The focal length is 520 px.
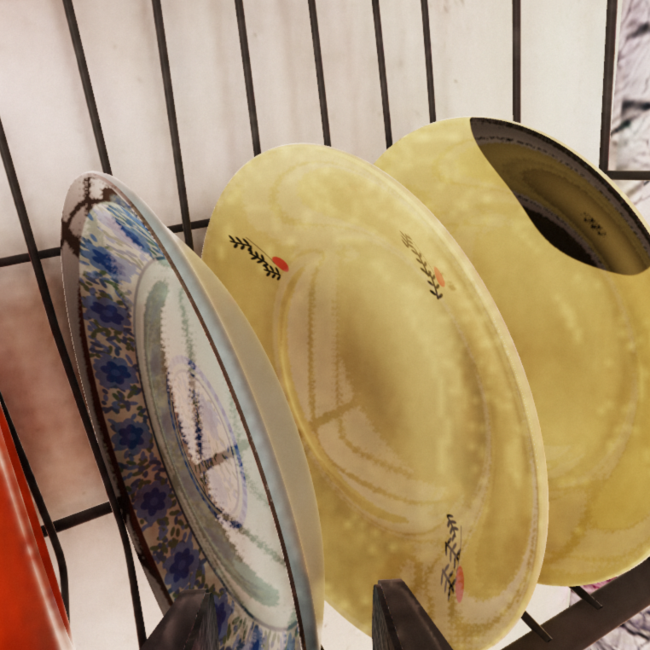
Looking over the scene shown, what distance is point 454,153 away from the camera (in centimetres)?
16.4

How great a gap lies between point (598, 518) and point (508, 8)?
22.8cm

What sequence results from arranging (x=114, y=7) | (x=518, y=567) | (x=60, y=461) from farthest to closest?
(x=60, y=461)
(x=114, y=7)
(x=518, y=567)

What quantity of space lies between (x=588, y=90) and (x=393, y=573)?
26.5cm

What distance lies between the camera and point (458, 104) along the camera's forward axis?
0.817 feet

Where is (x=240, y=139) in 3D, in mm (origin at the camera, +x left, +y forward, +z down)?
(34, 210, -75)

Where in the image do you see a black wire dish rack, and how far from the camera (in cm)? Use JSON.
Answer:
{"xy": [87, 516], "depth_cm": 19.9}

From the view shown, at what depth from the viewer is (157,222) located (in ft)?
0.30

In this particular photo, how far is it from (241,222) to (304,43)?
89 millimetres

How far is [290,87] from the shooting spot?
0.21 meters

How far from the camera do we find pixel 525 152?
0.14 m

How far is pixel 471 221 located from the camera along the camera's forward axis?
18.0 centimetres

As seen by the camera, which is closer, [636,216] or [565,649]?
[636,216]

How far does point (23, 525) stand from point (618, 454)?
0.15 metres

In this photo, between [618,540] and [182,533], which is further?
[182,533]

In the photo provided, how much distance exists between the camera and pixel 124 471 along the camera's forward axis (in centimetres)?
20.0

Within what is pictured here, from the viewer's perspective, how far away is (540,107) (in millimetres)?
270

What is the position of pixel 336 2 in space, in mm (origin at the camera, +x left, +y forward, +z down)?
(-5, 212, -132)
